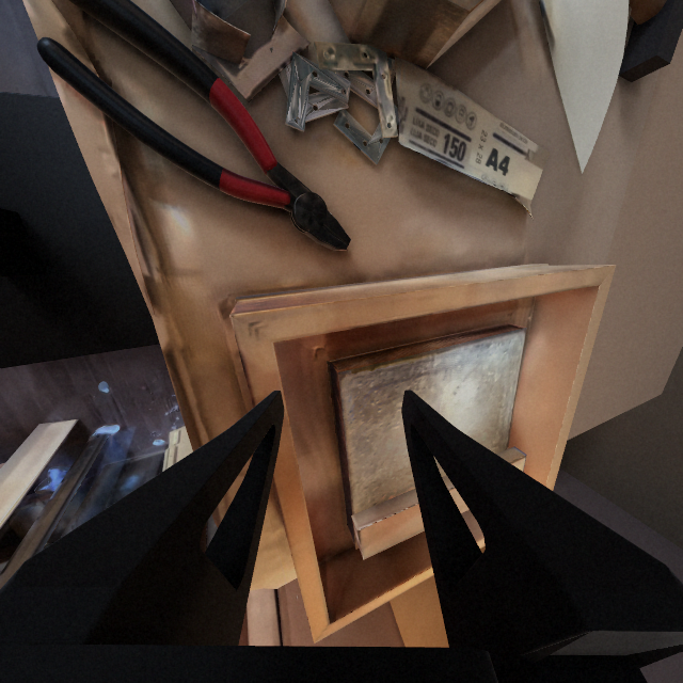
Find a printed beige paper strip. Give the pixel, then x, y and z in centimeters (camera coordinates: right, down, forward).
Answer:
(483, 145), at (12.5, -17.2, 20.3)

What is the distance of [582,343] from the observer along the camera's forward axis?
8.82 inches

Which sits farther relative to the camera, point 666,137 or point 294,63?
point 666,137

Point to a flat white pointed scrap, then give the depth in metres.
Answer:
(584, 62), 0.207 metres

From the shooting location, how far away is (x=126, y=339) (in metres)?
0.703

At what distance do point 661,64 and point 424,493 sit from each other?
0.438m

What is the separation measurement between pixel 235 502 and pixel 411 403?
7.5 centimetres

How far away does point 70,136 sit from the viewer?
21.59 inches

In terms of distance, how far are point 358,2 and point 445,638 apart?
3.654ft

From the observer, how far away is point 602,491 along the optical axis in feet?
3.412

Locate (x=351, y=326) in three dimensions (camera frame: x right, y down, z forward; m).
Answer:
(0.006, -0.009, 0.136)

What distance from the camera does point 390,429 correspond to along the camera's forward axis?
0.672ft

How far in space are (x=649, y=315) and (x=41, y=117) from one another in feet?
4.290

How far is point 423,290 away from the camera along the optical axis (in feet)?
0.476

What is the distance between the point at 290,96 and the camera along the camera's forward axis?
0.146 meters

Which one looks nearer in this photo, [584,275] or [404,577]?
[584,275]

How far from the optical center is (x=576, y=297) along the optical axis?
8.70 inches

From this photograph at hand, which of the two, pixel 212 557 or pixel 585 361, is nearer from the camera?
pixel 212 557

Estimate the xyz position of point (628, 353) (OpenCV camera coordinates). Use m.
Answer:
(0.515, 0.022, 0.416)
